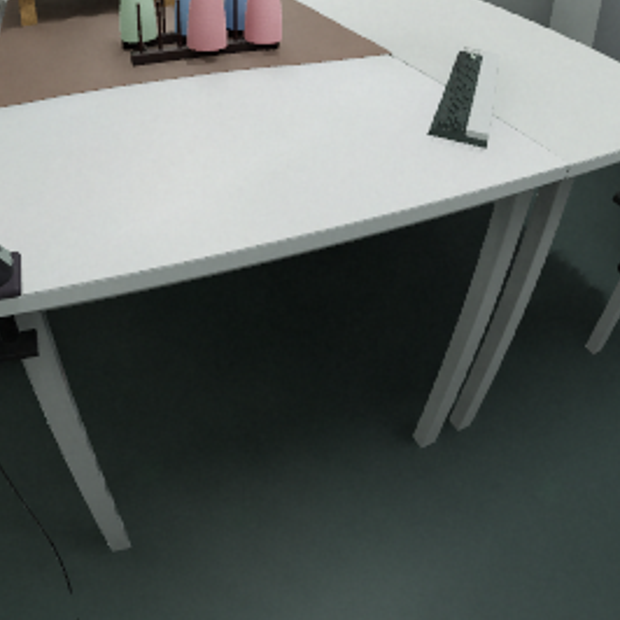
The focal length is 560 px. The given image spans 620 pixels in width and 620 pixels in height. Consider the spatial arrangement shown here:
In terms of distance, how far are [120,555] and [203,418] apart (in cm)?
38.8

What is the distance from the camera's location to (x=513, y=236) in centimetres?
85.1

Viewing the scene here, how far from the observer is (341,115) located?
0.812m

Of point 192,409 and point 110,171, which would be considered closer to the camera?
point 110,171

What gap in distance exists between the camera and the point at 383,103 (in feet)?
2.806

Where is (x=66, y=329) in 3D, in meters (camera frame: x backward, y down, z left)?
(-1.424, 0.076, 0.656)

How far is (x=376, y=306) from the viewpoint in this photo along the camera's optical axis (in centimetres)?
160.2

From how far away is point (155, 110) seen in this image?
78.7 centimetres

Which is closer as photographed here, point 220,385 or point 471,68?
point 471,68

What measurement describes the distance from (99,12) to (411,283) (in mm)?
1184

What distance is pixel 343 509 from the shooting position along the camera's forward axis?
1151 millimetres

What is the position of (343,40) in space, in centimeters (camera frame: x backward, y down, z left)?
(-108.3, -56.6, -8.2)

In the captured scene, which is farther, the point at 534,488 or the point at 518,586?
the point at 534,488

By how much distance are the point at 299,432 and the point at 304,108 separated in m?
0.755

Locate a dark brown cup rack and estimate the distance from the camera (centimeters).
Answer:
[148,59], 91.7 centimeters

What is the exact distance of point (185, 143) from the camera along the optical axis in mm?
718

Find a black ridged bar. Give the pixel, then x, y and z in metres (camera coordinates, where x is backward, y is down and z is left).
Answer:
(467,103), at (-0.845, -0.325, -0.266)

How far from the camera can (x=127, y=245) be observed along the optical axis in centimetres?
55.3

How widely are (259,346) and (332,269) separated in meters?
0.382
